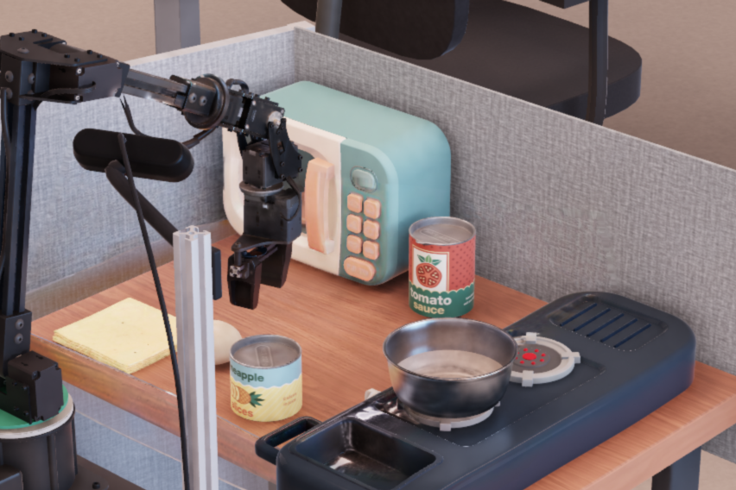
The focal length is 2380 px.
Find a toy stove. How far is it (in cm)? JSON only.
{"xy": [580, 338], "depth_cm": 220.8}
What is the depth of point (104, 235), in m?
2.465
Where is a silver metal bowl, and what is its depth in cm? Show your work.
Position in the image: (429, 370)
Edges: (388, 367), (512, 367)
Apparent size = 512 − 388 = 124 px
True size ≈ 10.7 cm
Distance = focal length × true size / apparent size = 2380 × 10.7 / 124 = 205.4 cm
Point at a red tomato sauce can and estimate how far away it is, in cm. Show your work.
Position in the image: (438, 268)
Edges: (408, 276), (474, 276)
Apparent size = 474 − 408 = 66 px
True size ≈ 6.4 cm
Distance = focal length × true size / apparent size = 2380 × 6.4 / 66 = 230.8 cm
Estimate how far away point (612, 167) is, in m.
2.271
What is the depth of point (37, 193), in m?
2.399
